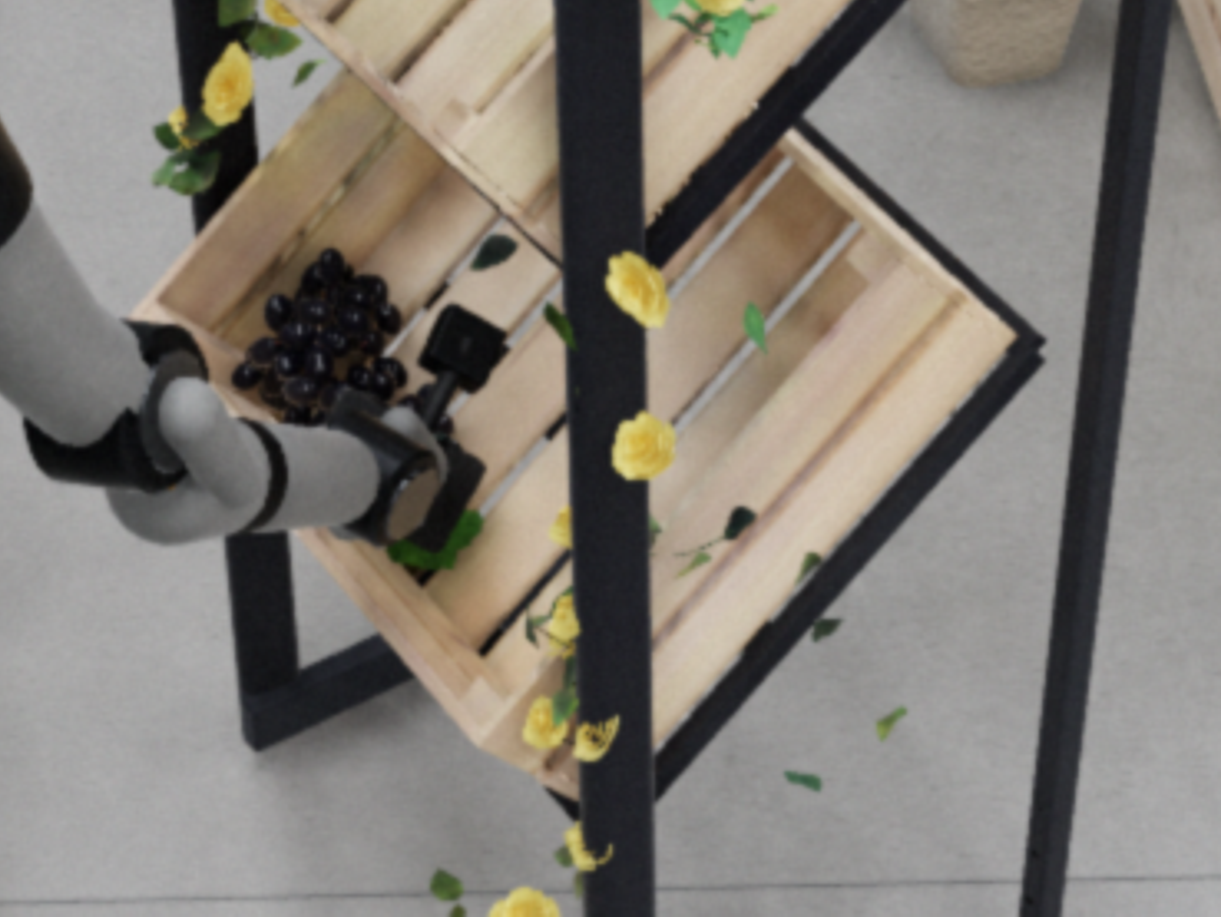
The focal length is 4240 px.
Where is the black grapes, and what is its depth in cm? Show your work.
Position in the image: (339, 322)
Opposite edges: (271, 406), (389, 288)
Size in pixels = √((389 - 271)² + (406 - 288)²) = 167 px
Physical size ≈ 11.1 cm
Distance = focal length · physical size / size in pixels = 4240 · 11.1 / 167 = 281.8 cm
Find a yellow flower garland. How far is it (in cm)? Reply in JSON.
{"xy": [550, 733], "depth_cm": 247.3}
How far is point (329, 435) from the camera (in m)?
2.37
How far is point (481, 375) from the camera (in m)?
2.59
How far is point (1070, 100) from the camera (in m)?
3.70
